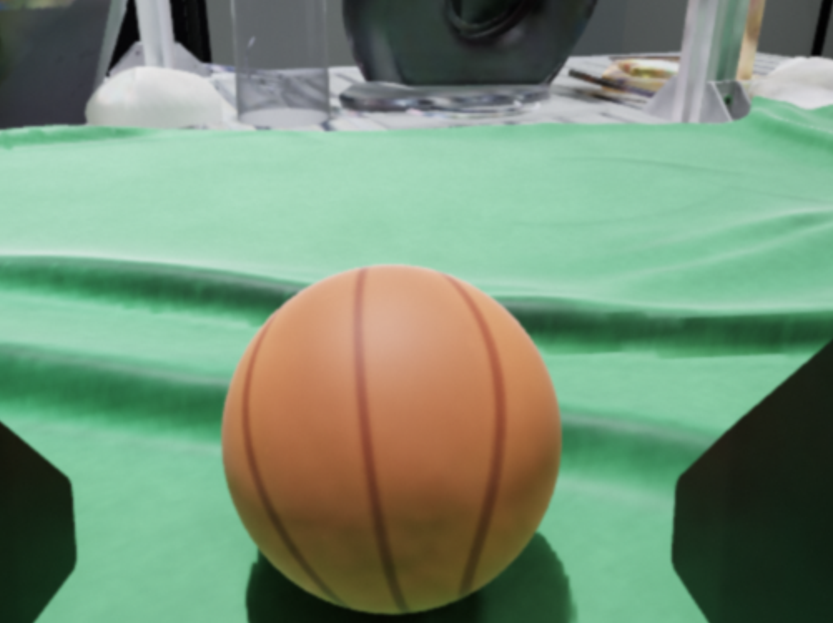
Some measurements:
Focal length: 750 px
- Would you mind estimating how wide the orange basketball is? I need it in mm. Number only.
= 54
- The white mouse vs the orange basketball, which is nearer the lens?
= orange basketball
